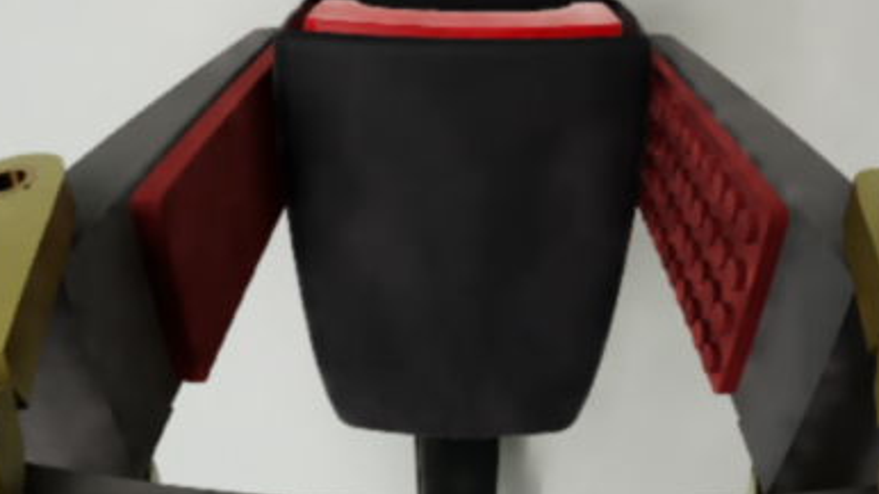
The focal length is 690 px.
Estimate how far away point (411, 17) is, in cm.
8.8
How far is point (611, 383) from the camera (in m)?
0.165
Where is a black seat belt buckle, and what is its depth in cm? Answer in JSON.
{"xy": [411, 294], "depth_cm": 9.8}
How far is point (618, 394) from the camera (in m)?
0.167
